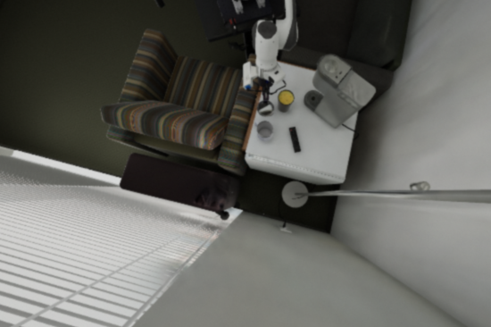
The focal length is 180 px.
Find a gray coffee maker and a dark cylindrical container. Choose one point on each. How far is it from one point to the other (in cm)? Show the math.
Gray coffee maker: pixel (349, 87), depth ≈ 77.7 cm
Dark cylindrical container: pixel (281, 105), depth ≈ 98.6 cm
Offset across the image ≈ 28.2 cm
Depth offset = 98.6 - 77.7 = 20.9 cm
Straight-line distance = √(offset across the image² + depth offset²) = √(28.2² + 20.9²) = 35.1 cm
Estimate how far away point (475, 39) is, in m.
0.698
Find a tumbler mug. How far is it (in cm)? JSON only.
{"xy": [263, 134], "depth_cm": 103.8}
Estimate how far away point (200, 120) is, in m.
1.037
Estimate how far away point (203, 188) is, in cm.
117.5
